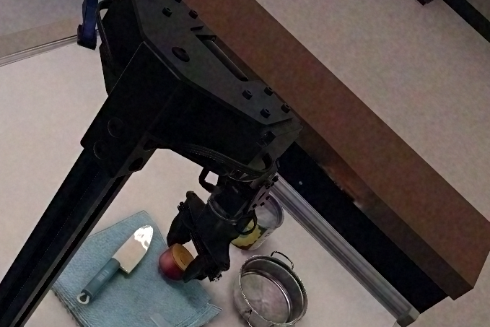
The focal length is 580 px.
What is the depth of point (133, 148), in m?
0.260
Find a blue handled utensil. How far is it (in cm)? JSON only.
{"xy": [133, 253], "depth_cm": 65.2}
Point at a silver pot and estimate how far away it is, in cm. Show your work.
Position in the image: (259, 284)
Edge pixels: (250, 257), (285, 326)
Size in pixels = sqrt((285 - 250)**2 + (326 - 257)**2) = 77 px
Actual size ~ 9.6 cm
Distance = focal length * actual size / size in pixels = 580 * 9.6 / 77 = 72.3 cm
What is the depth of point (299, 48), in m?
0.900
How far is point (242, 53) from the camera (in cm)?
81.1
